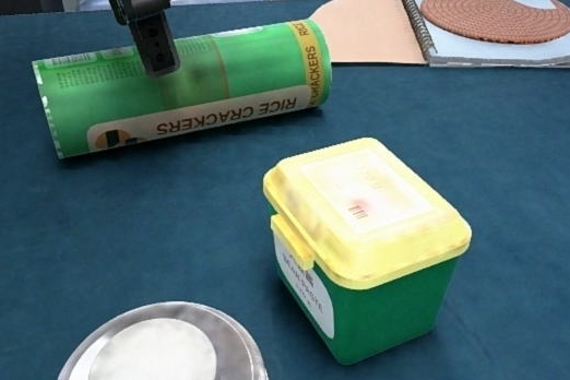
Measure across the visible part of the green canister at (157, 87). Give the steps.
Actual span ~ 19.7 cm
Opposite edges: (44, 110), (329, 53)
Apparent span = sqrt((329 - 44)**2 + (110 - 53)**2) = 291 px
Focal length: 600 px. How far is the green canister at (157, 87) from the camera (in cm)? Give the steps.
Distance = focal length * actual span / apparent span = 600 * 19.7 / 291 = 40.6 cm
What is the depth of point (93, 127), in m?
0.386
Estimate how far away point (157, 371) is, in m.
0.141
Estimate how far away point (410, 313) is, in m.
0.275
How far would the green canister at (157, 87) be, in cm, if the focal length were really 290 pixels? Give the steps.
Distance = focal length * actual span / apparent span = 290 * 19.7 / 291 = 19.6 cm
